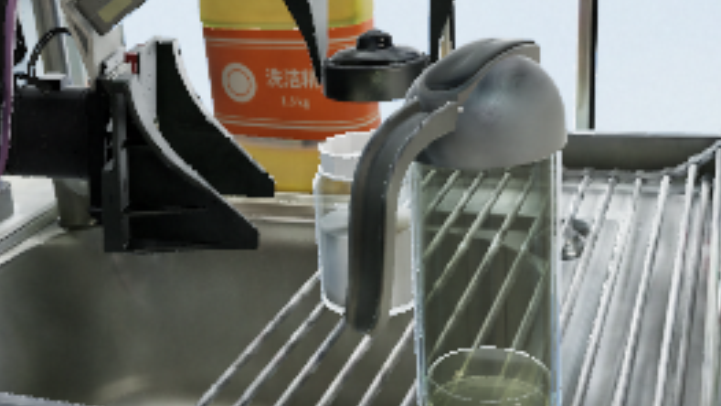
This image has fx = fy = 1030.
From the lens, the spot at pixel (121, 138) is about 21.8 inches away.
Measured from the camera, the handled bottle at (492, 226) is 17.4 inches away.
The distance from the spot at pixel (407, 141) to the handled bottle at (492, 226) is 2.3 inches.
The spot at pixel (45, 327) appears at a camera distance of 32.6 inches.
As far as I can tell, the spot at pixel (442, 9) is 22.0 inches from the camera.
The spot at pixel (121, 138) lies at a distance from the spot at pixel (442, 9) of about 7.3 inches.
